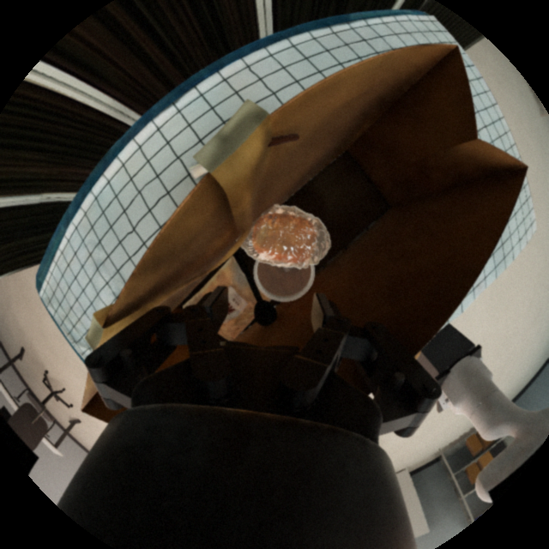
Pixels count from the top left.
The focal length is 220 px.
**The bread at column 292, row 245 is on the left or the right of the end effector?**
It's right for the bread at column 292, row 245.

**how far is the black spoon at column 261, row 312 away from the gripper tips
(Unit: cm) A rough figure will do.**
I'd put it at 16 cm.

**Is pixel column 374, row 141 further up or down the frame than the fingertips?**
Pixel column 374, row 141 is further up in the frame.

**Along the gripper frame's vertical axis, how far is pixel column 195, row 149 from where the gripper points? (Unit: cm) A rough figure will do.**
You'd move 17 cm up.

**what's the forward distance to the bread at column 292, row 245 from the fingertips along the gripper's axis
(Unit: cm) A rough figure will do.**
About 10 cm.

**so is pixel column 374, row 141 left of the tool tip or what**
no

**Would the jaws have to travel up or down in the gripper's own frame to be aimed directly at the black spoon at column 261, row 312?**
It's down in the gripper's frame.

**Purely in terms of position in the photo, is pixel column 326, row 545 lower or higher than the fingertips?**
In the photo, pixel column 326, row 545 appears lower than the fingertips.

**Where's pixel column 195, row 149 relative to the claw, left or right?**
From what I can see, left.

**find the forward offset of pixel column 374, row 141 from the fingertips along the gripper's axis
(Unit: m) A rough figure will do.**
About 0.11 m, forward only.

